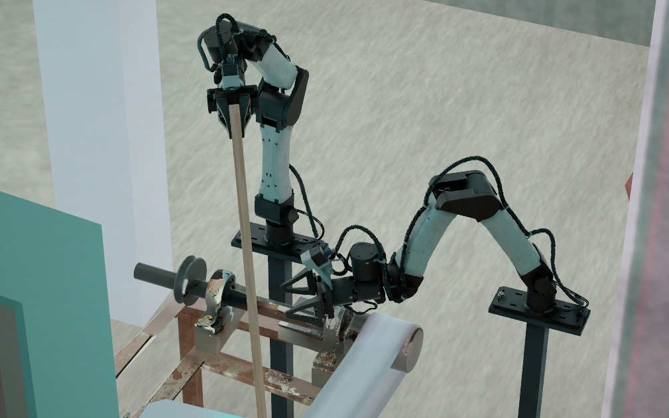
The photo places the white sanding belt at [377, 384] at a depth of 3.67 meters.
The vector from the white sanding belt at [377, 384] to the brown wooden stick at [256, 345] has a length of 0.29 meters.
The point at [504, 232] and the point at [276, 360] are 0.81 meters apart.
